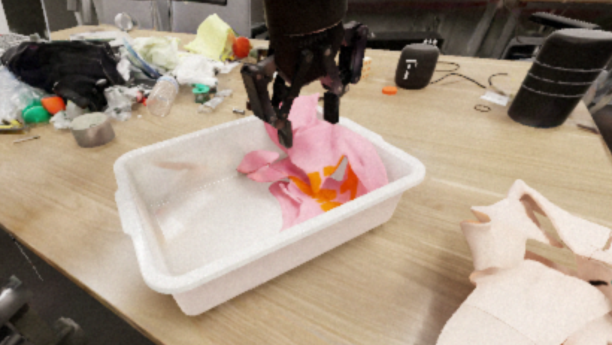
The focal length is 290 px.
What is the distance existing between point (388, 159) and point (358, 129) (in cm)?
7.2

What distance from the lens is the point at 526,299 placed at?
279 millimetres

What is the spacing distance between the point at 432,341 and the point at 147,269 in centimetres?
29.6

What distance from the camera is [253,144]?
50.8 centimetres

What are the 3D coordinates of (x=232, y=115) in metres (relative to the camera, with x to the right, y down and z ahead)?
(-0.198, -0.141, 0.717)

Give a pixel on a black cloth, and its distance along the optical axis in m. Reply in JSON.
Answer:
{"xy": [51, 72], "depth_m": 0.630}

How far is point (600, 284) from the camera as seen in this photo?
0.976ft

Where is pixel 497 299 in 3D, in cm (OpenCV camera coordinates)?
(16.0, 11.3, 28.0)

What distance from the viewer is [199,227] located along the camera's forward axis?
0.40 meters

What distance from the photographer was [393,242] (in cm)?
41.8

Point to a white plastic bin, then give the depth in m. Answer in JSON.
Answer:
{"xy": [223, 253], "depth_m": 0.367}

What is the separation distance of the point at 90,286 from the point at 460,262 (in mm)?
474

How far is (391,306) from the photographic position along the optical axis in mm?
338

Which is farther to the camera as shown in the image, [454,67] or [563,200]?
[454,67]

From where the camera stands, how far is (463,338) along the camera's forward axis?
267mm

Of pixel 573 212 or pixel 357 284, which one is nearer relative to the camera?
pixel 357 284

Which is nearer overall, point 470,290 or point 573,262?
point 470,290

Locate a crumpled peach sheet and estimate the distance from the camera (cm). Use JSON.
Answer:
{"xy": [584, 326], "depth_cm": 27.7}

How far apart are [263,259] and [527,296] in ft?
0.76

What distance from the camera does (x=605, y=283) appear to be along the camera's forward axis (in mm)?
294

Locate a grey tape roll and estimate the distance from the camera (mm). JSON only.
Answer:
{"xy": [96, 129], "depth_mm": 547}
